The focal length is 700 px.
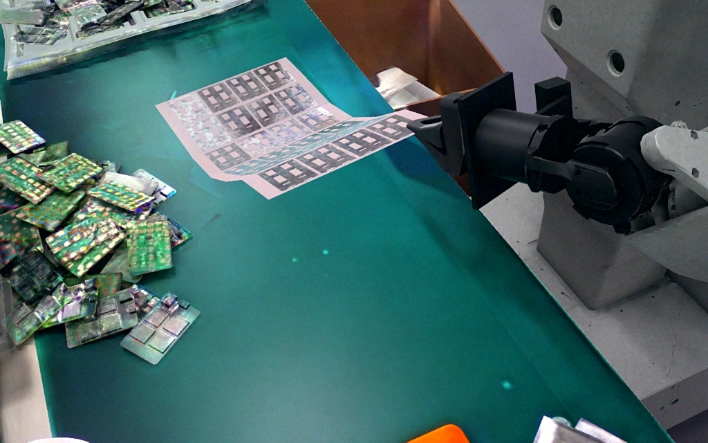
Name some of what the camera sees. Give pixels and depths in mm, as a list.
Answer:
- circuit board (36, 21): 1008 mm

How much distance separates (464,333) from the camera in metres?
0.630

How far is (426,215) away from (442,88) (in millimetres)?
1193

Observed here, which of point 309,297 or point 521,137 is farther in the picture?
point 309,297

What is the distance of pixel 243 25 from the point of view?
102.5 centimetres

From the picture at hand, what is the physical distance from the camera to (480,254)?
0.693 meters

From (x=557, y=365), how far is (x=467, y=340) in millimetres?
79

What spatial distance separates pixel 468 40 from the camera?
1.598m

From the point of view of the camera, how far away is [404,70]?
6.364 feet

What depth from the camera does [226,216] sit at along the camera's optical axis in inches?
29.55

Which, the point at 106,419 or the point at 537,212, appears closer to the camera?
the point at 106,419

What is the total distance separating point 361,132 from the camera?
68.6 cm

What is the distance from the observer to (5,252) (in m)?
0.701

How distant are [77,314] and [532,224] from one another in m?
0.907

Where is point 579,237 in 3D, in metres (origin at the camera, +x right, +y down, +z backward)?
(0.365, 0.025, -1.140)

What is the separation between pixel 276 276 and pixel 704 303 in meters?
0.816

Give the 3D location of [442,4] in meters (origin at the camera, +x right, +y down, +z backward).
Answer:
(0.216, -0.527, -1.711)

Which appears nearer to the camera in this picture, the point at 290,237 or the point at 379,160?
the point at 290,237
